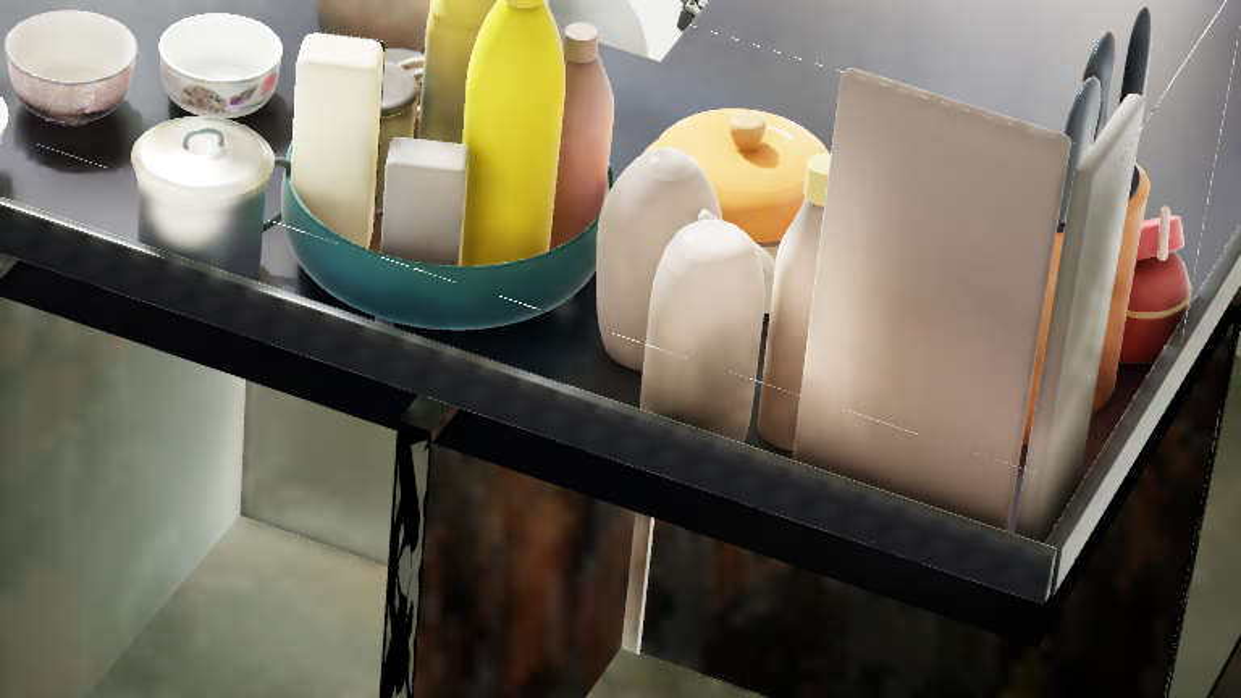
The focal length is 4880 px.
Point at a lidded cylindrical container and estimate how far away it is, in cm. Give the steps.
Location: (202, 233)
Edge pixels: (183, 256), (228, 119)
Size in pixels = √((228 − 183)² + (256 − 119)²) = 144 px
Real size ≈ 12.3 cm
Depth = focal length × real size / size in pixels = 4880 × 12.3 / 144 = 416.8 cm
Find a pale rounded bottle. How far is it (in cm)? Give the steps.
Location: (716, 315)
Edge pixels: (649, 314), (761, 332)
Size in pixels = √((761 − 649)² + (332 − 314)²) = 113 px
Real size ≈ 8.8 cm
Depth = focal length × real size / size in pixels = 4880 × 8.8 / 113 = 380.0 cm
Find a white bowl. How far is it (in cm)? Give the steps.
Location: (238, 49)
Edge pixels: (160, 59), (279, 71)
Size in pixels = √((279 − 160)² + (71 − 59)²) = 120 px
Real size ≈ 10.3 cm
Depth = focal length × real size / size in pixels = 4880 × 10.3 / 120 = 418.9 cm
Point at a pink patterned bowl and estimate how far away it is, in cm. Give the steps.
Location: (70, 70)
Edge pixels: (8, 67), (134, 67)
Size in pixels = 134 − 8 = 126 px
Real size ≈ 10.6 cm
Depth = focal length × real size / size in pixels = 4880 × 10.6 / 126 = 410.5 cm
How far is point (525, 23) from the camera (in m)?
3.86
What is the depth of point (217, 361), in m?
4.01
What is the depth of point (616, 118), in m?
4.26
